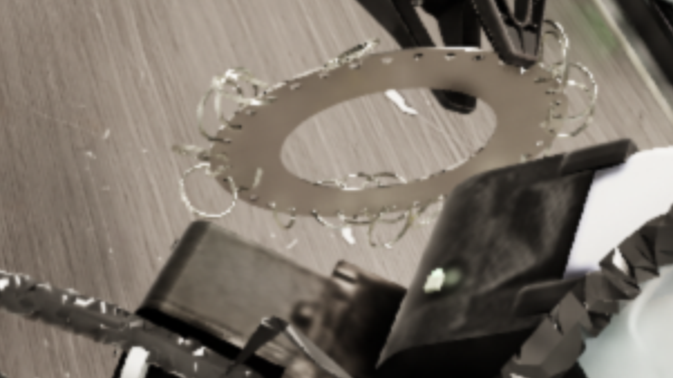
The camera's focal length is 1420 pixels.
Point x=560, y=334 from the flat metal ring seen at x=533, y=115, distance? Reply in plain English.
About 0.238 m.
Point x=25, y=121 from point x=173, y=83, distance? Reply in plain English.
About 0.088 m.
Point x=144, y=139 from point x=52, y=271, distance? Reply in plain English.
About 0.104 m.
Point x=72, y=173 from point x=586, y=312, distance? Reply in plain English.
About 0.473 m.
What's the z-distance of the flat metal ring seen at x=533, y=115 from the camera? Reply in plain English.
Depth: 0.553 m.
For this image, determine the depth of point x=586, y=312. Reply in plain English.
Point x=586, y=312 sits about 0.322 m away.
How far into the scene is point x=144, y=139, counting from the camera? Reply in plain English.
Point x=144, y=139 sits about 0.774 m away.
